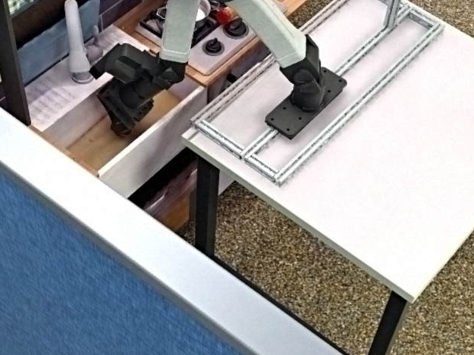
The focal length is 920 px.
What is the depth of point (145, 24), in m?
2.033
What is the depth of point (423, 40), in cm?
203.6
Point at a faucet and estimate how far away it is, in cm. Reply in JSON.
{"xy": [80, 65], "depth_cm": 174.8}
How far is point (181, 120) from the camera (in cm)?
198.3
